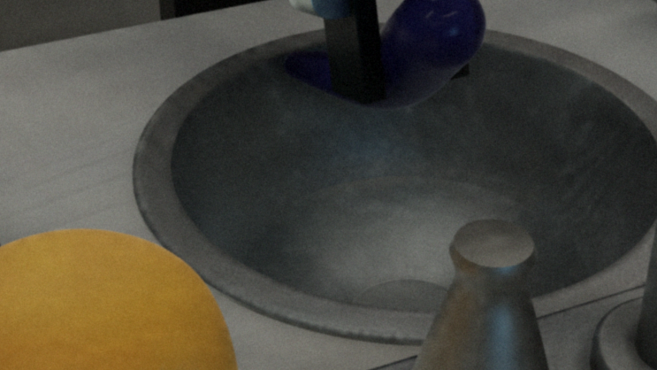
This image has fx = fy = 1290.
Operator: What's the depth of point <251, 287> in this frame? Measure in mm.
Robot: about 323 mm
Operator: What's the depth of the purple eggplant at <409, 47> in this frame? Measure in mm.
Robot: about 343 mm
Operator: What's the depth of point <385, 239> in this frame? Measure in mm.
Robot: about 433 mm
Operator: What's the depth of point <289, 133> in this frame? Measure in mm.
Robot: about 428 mm
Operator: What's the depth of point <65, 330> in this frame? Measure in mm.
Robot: about 220 mm
